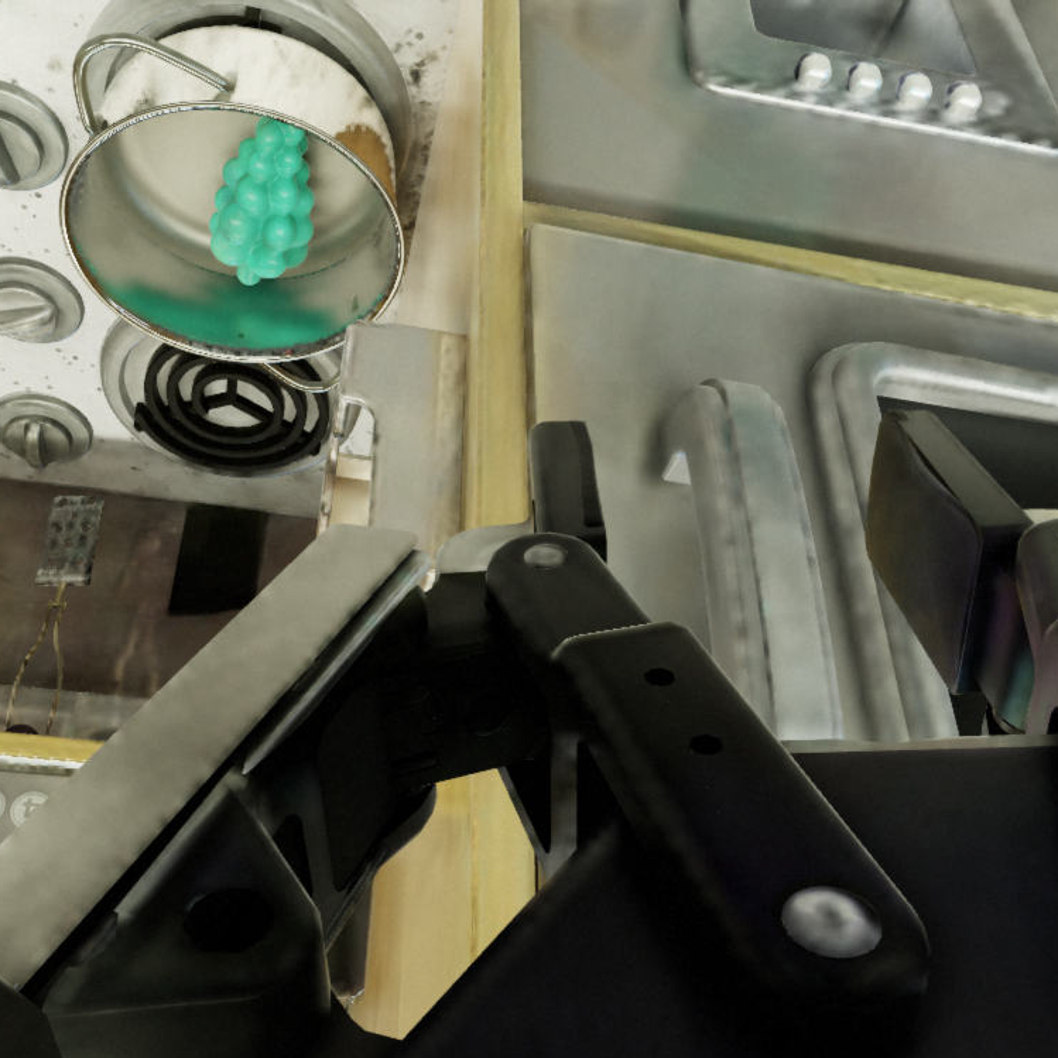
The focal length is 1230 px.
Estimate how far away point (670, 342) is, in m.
0.31
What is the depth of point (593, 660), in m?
0.10
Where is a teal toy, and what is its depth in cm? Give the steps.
Location: (250, 226)
Opposite edges: (216, 192), (310, 212)
Apparent size = sqrt((310 - 216)^2 + (212 - 192)^2) = 96 px
Real size: about 3.9 cm
Distance from the camera = focal length * real size / apparent size = 1230 * 3.9 / 96 = 50.0 cm
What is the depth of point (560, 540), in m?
0.13
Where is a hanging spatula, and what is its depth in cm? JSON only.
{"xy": [67, 561], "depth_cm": 61.9}
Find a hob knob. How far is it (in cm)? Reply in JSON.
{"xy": [2, 308], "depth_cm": 58.8}
